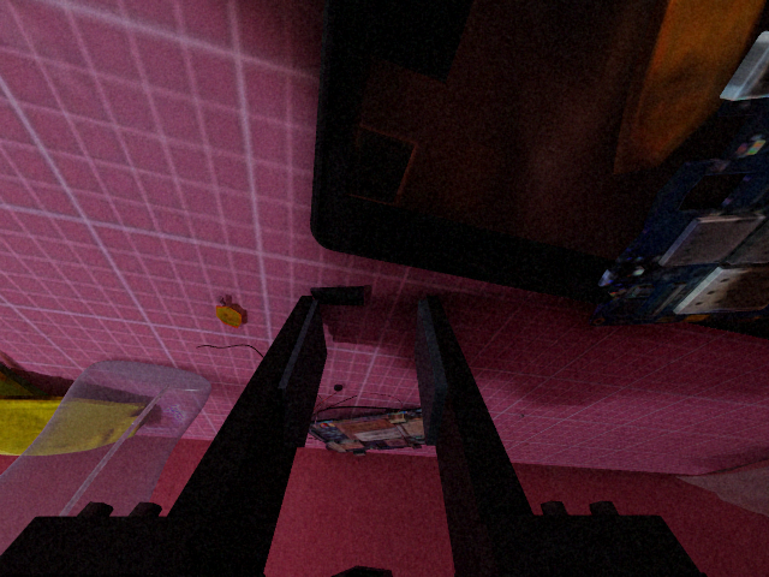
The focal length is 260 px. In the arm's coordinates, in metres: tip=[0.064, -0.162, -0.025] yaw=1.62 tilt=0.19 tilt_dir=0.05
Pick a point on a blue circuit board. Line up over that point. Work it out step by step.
Blue circuit board: pixel (398, 433)
Where the gripper would land: (371, 316)
Gap right in the picture ≈ 0.016 m
Gap up in the picture ≈ -0.121 m
Picture right, in the arm's axes = (cos(yaw), sin(yaw)) = (cos(1.62), sin(1.62)) = (-0.049, 0.999)
Picture up, in the arm's axes = (-sin(yaw), cos(yaw)) = (-0.999, -0.049)
Move = gap right × picture right + gap up × picture up = 0.016 × (-0.049, 0.999) + (-0.121) × (-0.999, -0.049) = (0.120, 0.022) m
New position = tip + move = (0.064, -0.162) + (0.120, 0.022) = (0.184, -0.140) m
Distance to move = √(0.120² + 0.022²) = 0.122 m
Lined up to begin with (within 0.02 m)? 0.122 ≥ 0.02, so no
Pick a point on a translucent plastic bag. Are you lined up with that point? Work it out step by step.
Translucent plastic bag: pixel (749, 486)
Where the gripper would land: (371, 316)
Gap right in the picture ≈ 0.311 m
Gap up in the picture ≈ -0.188 m
Picture right, in the arm's axes = (cos(yaw), sin(yaw)) = (cos(1.62), sin(1.62)) = (-0.049, 0.999)
Picture up, in the arm's axes = (-sin(yaw), cos(yaw)) = (-0.999, -0.049)
Move = gap right × picture right + gap up × picture up = 0.311 × (-0.049, 0.999) + (-0.188) × (-0.999, -0.049) = (0.173, 0.320) m
New position = tip + move = (0.064, -0.162) + (0.173, 0.320) = (0.237, 0.158) m
Distance to move = √(0.173² + 0.320²) = 0.364 m
Lined up (within 0.02 m)? 0.364 ≥ 0.02, so no
